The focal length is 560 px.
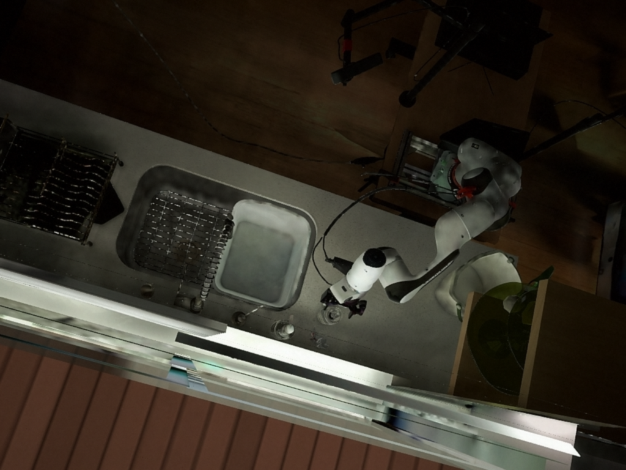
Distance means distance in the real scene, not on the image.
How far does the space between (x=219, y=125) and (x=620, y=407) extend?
2.371 metres

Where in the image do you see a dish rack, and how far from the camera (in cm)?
(52, 196), 190.3 cm

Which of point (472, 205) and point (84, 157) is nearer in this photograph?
point (472, 205)

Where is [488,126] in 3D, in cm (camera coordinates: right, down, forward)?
(75.1, -46.1, 240.0)

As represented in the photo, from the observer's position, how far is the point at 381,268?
5.501ft

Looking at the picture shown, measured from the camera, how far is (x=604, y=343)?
52.05 inches

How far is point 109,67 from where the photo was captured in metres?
2.992

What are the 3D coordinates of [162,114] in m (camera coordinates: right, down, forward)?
(-0.804, -0.644, 3.010)

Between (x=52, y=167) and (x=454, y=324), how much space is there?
1552 mm

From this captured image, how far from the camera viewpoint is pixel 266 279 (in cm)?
227.7

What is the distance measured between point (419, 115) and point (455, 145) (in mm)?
254

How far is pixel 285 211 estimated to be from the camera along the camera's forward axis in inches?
84.23

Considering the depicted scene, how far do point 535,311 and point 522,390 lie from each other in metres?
0.187

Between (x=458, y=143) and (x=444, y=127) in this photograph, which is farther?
(x=444, y=127)

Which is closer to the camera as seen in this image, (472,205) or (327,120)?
(472,205)

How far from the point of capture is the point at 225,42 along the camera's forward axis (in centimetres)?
316.7

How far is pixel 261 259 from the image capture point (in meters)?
2.287

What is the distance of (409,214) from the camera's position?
254.0cm
